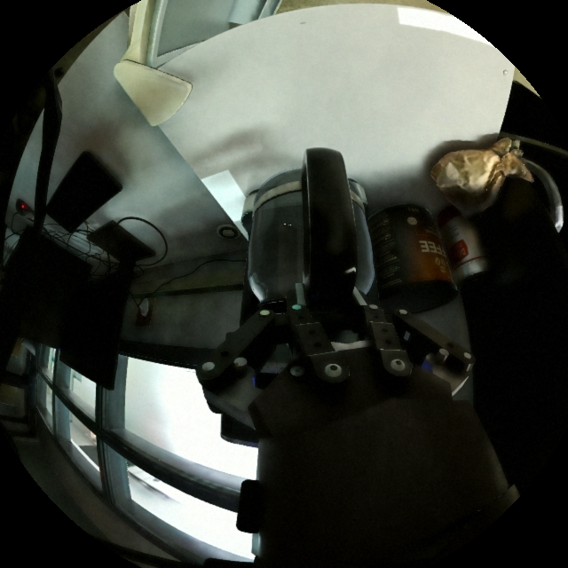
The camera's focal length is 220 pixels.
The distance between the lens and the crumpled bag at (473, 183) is 19.9 cm.
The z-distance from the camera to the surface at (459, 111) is 15.2 cm.
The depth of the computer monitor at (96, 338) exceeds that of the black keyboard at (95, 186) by 6.0 cm.
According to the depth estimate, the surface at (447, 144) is 20.4 cm from the camera.
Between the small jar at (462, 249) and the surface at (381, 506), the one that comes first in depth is the surface at (381, 506).
